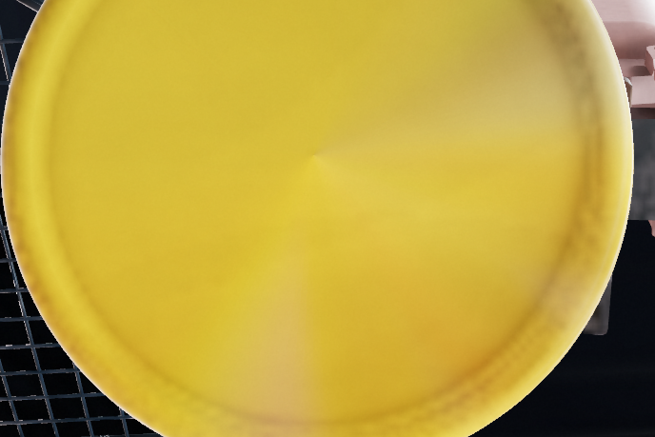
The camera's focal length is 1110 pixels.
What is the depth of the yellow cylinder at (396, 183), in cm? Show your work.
Actual span: about 5.9 cm
Endpoints: (1, 183), (633, 183)
Apparent span = 633 - 1 = 632 px
Distance from the camera = focal length * actual span / apparent span = 1110 * 5.9 / 632 = 10.4 cm
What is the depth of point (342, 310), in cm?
10.3
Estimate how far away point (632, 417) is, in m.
1.802
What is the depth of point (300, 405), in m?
0.103
